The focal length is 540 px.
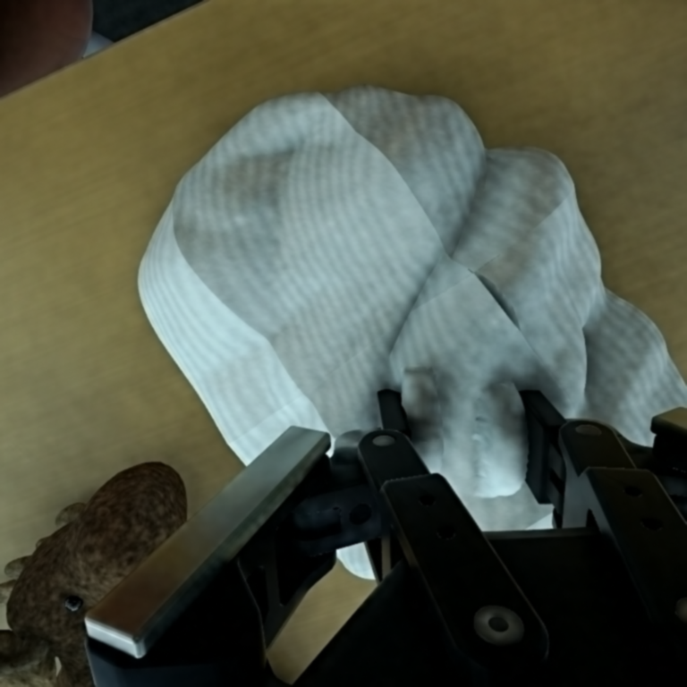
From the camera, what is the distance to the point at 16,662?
0.183 metres

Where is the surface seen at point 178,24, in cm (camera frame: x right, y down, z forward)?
(-5.7, -11.1, 18.6)

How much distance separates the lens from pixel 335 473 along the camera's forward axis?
0.392 feet

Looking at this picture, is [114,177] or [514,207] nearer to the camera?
[514,207]

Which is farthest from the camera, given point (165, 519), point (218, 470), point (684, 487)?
point (218, 470)

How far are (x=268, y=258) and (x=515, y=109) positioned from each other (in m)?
0.112

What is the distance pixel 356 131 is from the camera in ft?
0.470

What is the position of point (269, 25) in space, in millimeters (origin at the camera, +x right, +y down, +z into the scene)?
(-26, -110, 186)

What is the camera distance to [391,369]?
15.2 cm

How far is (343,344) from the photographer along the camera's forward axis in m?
0.153

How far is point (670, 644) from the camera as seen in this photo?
0.212 feet

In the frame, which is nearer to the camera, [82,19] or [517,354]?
[517,354]

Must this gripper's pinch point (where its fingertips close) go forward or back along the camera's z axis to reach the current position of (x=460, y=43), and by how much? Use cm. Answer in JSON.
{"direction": "forward", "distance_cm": 1.9}

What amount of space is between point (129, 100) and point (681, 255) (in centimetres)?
21.6

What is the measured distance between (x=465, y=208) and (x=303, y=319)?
55 mm

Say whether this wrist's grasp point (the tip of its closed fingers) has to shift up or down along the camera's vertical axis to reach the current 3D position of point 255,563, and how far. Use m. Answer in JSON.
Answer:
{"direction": "down", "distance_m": 0.019}

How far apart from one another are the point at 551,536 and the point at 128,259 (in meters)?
0.184

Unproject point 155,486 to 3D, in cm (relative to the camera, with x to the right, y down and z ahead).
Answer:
(-6.8, 5.2, 19.5)

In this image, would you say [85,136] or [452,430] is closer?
[452,430]

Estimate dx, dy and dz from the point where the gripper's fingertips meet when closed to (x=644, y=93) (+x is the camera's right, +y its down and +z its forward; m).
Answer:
(0.074, -0.108, 0.023)

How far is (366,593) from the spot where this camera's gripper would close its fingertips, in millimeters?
145

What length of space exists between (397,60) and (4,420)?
22.1cm

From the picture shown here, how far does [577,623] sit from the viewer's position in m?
0.074

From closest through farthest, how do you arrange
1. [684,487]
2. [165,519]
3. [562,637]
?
[562,637]
[684,487]
[165,519]

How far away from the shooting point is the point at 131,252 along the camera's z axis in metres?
0.213

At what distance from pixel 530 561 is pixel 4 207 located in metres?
0.220

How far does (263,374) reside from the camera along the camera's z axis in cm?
16.0
